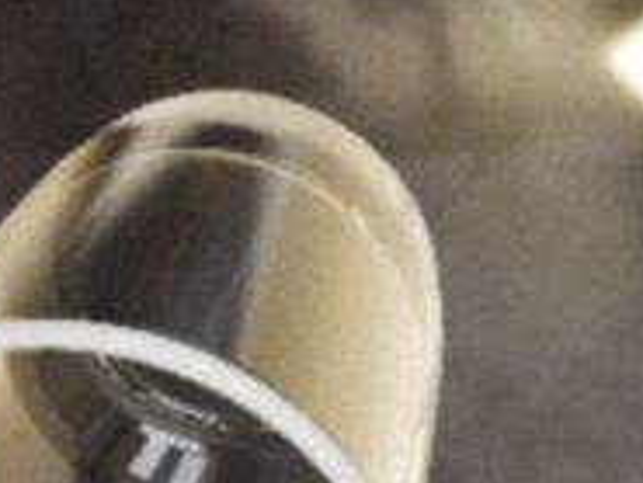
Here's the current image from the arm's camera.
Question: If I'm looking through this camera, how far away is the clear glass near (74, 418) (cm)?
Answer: 26.0 cm

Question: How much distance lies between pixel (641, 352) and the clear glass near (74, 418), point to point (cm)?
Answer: 9.0 cm

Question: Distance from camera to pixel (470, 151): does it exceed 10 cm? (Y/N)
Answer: Y

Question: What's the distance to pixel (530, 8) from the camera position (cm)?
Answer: 23.9 cm

